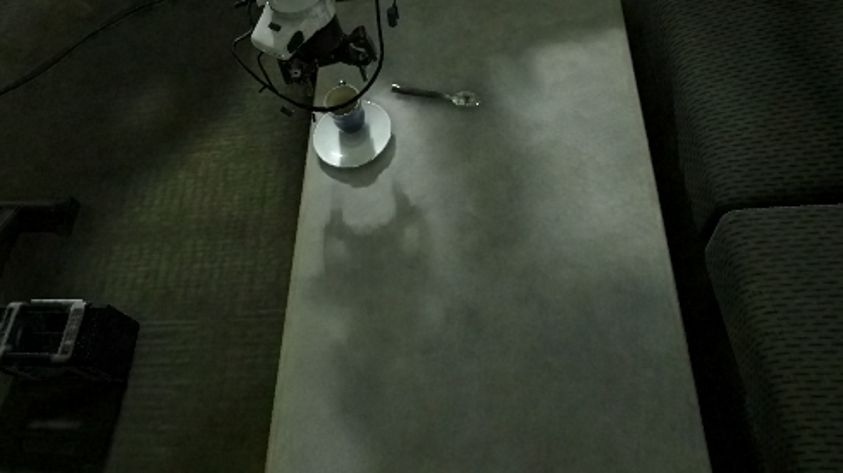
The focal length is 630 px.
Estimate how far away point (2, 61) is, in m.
2.174
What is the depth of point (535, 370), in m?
0.843
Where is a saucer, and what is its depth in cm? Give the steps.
Pixel: (367, 150)
Opposite edges: (315, 148), (390, 123)
Span in pixels = sqrt((390 - 315)^2 + (148 - 123)^2) = 79 px
Real span: about 13.8 cm
Depth = focal length * real span / span in pixels = 630 * 13.8 / 79 = 110.1 cm
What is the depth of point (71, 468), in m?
1.378
